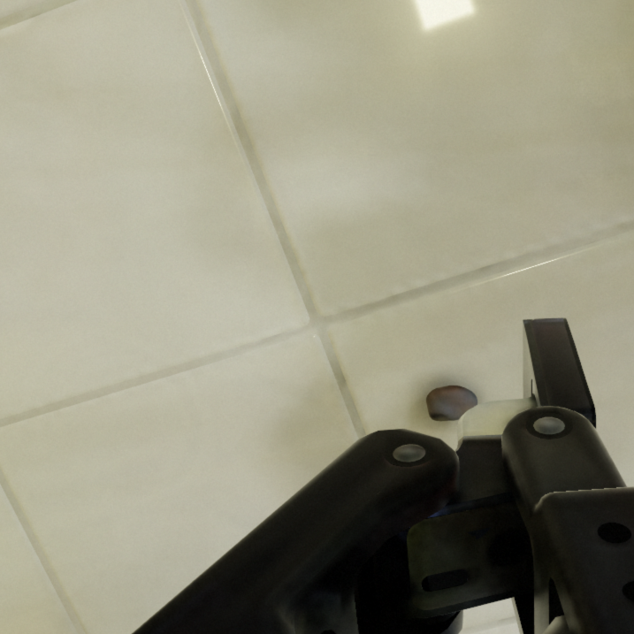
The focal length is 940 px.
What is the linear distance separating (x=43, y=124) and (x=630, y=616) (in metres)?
0.219

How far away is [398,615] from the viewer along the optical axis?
12.2 centimetres

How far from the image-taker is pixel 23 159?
0.862 feet

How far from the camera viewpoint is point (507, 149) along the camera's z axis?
245 millimetres

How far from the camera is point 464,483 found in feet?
0.397

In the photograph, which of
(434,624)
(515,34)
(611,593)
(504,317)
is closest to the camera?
(611,593)

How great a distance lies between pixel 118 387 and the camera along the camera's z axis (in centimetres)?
28.4

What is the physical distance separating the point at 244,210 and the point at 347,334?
0.045 meters

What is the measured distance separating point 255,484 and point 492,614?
0.085 meters

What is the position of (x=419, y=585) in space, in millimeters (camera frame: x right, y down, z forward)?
(13, 33, 118)

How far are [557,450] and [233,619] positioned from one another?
0.046 metres

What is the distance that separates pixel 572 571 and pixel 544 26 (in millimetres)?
178

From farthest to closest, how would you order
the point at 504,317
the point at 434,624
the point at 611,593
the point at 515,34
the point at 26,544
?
the point at 26,544 > the point at 504,317 > the point at 515,34 > the point at 434,624 > the point at 611,593

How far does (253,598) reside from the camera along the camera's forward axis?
0.311 feet

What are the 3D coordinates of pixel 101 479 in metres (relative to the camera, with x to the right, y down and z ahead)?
(-0.066, 0.050, 0.295)

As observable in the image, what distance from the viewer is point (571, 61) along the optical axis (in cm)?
23.5

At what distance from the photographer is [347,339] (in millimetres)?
269

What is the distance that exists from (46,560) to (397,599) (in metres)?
0.215

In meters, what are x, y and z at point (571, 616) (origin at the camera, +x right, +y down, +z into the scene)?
(0.023, 0.028, 0.086)

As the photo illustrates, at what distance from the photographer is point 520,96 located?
240mm

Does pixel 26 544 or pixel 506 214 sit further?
pixel 26 544

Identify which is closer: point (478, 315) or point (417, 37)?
point (417, 37)

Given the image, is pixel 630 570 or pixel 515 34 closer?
pixel 630 570
